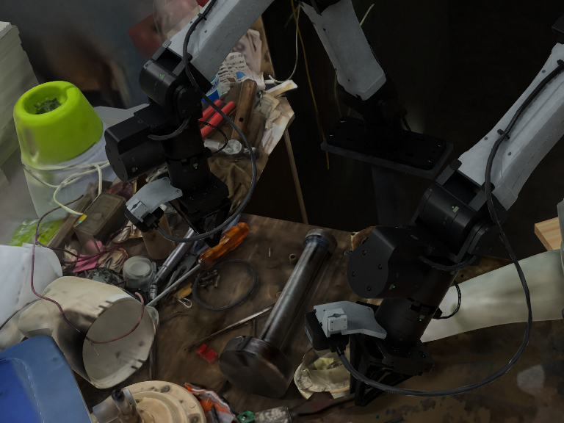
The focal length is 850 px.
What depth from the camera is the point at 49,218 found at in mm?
1543

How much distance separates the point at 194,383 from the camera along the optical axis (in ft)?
3.777

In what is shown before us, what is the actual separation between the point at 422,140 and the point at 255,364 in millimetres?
524

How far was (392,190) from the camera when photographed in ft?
4.864

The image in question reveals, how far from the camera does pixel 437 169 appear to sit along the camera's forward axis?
1384mm

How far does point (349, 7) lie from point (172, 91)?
297mm

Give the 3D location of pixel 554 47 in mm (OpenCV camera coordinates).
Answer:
(286, -172, 896)

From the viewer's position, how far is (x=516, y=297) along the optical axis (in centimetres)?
101.0

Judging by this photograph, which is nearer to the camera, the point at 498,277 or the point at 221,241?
the point at 498,277

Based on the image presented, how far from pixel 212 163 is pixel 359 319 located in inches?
23.24

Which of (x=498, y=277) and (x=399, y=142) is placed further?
(x=399, y=142)

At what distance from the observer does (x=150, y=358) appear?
121.8 cm

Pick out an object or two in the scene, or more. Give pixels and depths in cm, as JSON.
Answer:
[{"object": "flanged steel cylinder", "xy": [245, 361], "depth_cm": 110.6}, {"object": "hammer", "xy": [247, 84], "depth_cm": 154.7}, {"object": "thin rod", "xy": [202, 341], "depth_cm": 122.6}]

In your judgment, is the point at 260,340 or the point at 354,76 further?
the point at 354,76

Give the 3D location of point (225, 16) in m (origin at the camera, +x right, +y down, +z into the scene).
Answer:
(-0.072, -0.246, 1.077)

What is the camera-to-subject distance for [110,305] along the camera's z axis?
112.8 centimetres

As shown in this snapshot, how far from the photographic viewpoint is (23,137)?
145.6cm

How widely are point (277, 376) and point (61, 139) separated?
605 mm
